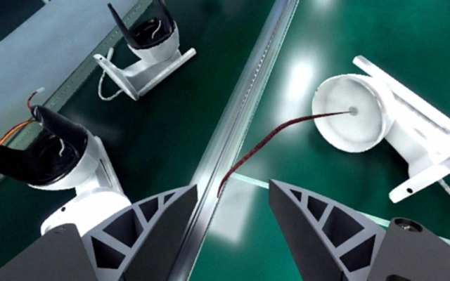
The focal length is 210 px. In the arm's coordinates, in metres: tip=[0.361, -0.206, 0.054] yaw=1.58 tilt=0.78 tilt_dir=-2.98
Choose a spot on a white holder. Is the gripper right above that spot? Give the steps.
White holder: pixel (342, 117)
Going straight down, the gripper lands at: (251, 226)
Offset right in the picture: about 0.124 m
Offset up in the picture: about 0.118 m
Picture right, in the arm's axes = (cos(yaw), sin(yaw)) = (cos(1.58), sin(1.58)) = (-0.009, 1.000)
Picture up, in the arm's axes = (-sin(yaw), cos(yaw)) = (-1.000, -0.009)
Move = offset right * picture right + offset up * picture up = 0.124 * (-0.009, 1.000) + 0.118 * (-1.000, -0.009) = (-0.119, 0.123) m
Goal = tip + move = (0.361, -0.206) + (-0.119, 0.123) = (0.242, -0.083) m
Distance to move = sqrt((-0.119)^2 + 0.123^2) = 0.171 m
Lined up (within 0.02 m)? 0.171 >= 0.02, so no
